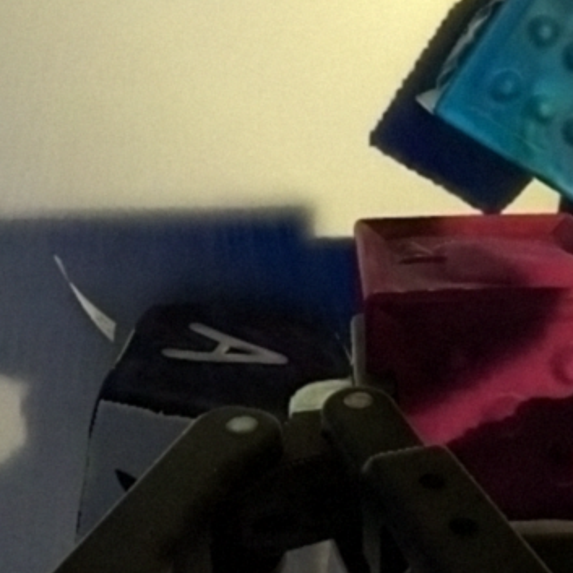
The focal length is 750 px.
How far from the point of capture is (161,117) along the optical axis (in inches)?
10.63

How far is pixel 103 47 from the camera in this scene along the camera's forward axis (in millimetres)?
263

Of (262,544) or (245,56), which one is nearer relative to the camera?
(262,544)

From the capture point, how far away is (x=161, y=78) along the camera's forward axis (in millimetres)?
265

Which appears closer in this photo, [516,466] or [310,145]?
[516,466]

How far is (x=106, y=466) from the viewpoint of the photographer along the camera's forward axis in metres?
0.228

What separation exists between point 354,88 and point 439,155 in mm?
39

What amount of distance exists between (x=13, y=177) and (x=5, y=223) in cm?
1.8

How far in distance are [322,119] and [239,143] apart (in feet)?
0.103

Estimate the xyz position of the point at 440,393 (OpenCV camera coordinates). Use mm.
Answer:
(29, 20, 139)

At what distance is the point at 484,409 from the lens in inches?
5.50

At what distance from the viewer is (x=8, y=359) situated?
1.001 feet

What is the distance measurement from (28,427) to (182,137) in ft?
0.444

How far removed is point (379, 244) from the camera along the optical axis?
16.5 cm

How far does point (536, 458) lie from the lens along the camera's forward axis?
143mm

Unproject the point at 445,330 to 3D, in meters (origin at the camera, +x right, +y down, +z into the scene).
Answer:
(0.029, 0.008, 0.134)

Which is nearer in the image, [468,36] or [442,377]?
[442,377]
